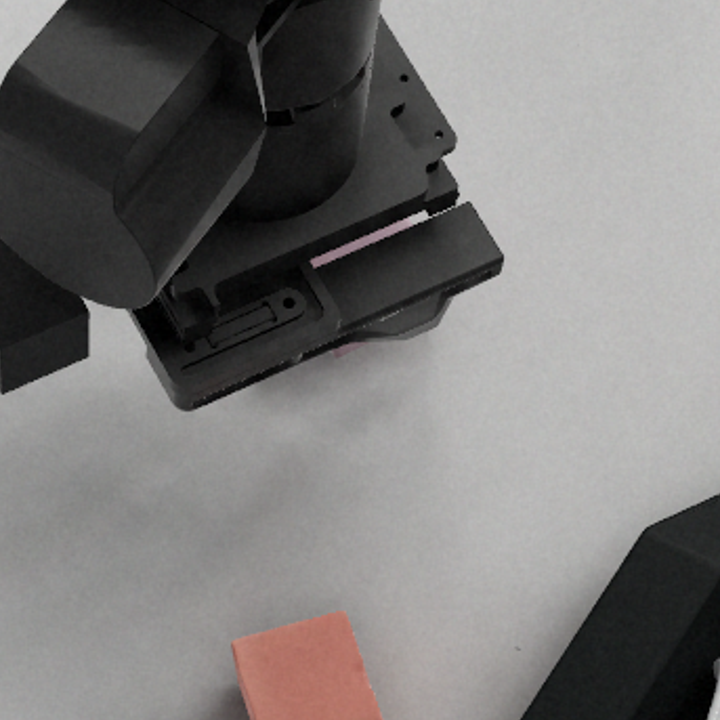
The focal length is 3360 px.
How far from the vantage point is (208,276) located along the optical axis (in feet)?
2.917

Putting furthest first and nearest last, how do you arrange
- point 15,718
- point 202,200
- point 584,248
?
point 584,248 → point 15,718 → point 202,200

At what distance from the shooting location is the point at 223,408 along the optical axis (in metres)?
1.014

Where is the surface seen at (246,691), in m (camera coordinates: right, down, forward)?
(-0.032, 0.093, 0.941)

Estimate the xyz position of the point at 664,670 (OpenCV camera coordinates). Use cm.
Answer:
(8.6, 8.8, 94.8)

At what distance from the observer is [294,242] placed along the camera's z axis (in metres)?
0.896

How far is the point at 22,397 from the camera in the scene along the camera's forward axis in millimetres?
1016

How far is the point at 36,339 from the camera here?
844mm

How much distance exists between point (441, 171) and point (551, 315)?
4.85 inches

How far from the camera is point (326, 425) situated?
101.2 cm

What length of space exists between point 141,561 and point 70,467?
0.038 m

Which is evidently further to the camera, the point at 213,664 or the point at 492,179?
the point at 492,179

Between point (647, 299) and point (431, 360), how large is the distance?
70 mm

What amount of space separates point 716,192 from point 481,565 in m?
0.146

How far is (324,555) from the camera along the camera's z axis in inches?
39.11

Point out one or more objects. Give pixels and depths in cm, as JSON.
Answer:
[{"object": "orange cube", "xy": [290, 691], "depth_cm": 94.1}]

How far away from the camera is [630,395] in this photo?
3.332ft

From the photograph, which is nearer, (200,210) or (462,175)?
(200,210)
